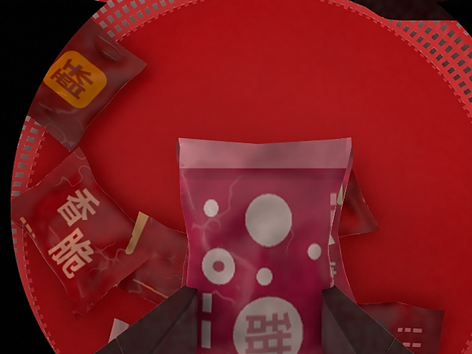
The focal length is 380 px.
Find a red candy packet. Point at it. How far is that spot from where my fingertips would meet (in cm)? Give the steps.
Where the fingertips would meet: pixel (256, 298), depth ≈ 12.0 cm
Red candy packet: pixel (80, 212), depth ≈ 17.1 cm
Ahead = object depth - fingertip depth = 17.1 - 12.0 = 5.1 cm
Right of the fingertips ≈ -8.1 cm
Down from the fingertips ≈ -2.2 cm
Total distance = √(ahead² + right² + down²) = √(5.1² + (-8.1)² + (-2.2)²) = 9.8 cm
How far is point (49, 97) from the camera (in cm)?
18.1
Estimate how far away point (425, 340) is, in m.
0.169
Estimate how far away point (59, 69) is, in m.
0.182
